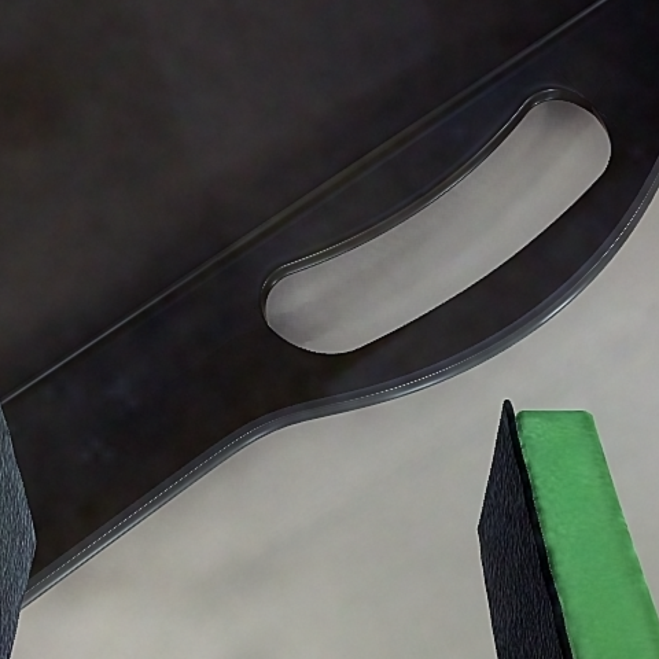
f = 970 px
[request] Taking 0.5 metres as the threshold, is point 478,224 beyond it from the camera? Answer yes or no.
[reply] no
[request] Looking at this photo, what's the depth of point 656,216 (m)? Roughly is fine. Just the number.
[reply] 0.25
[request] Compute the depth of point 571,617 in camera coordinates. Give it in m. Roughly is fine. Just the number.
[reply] 0.08
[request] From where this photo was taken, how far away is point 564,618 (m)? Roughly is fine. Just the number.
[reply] 0.08
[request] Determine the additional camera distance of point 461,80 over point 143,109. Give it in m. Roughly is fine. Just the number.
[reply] 0.03
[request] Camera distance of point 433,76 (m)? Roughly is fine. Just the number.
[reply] 0.20
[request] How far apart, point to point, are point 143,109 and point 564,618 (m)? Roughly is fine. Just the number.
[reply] 0.12
